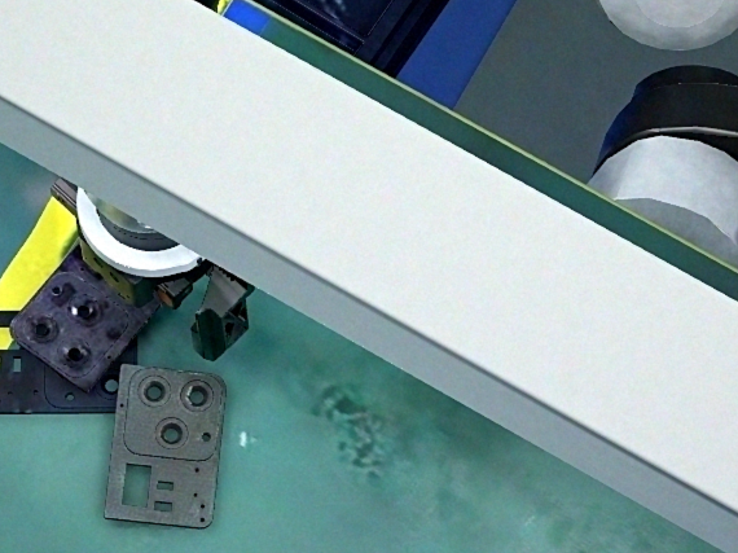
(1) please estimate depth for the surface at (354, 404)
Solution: 189 cm.
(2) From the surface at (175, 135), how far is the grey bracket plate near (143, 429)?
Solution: 104 cm.
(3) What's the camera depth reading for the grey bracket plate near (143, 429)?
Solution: 187 cm.
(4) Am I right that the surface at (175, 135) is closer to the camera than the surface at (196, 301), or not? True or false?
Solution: True.
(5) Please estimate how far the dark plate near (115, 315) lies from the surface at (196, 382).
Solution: 5 cm.
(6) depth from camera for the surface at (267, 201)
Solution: 84 cm.
